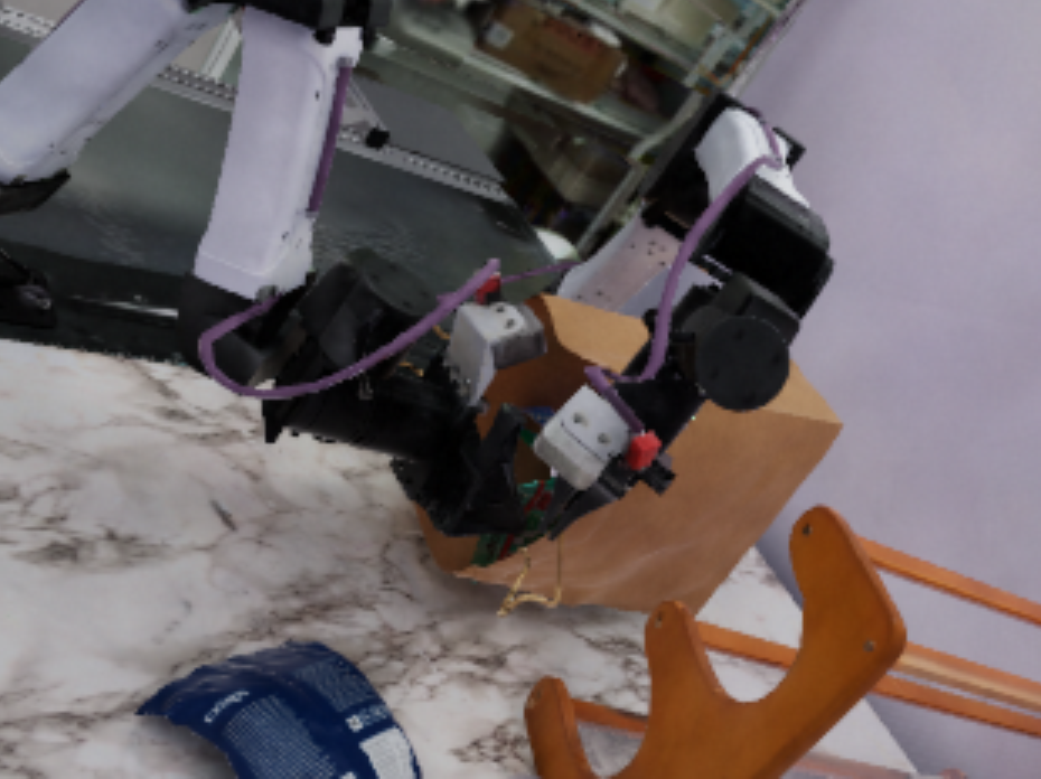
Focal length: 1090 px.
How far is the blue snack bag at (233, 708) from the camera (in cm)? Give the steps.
Physical size ~ 14.4 cm
Endpoints: (141, 708), (389, 708)
Size in the image = 389 - 141 = 248 px
Depth = focal length * physical size / size in the image = 1090 * 14.4 / 248 = 63.3 cm
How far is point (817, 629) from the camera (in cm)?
61.6
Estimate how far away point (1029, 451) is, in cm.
111.7
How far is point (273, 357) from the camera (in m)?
0.705
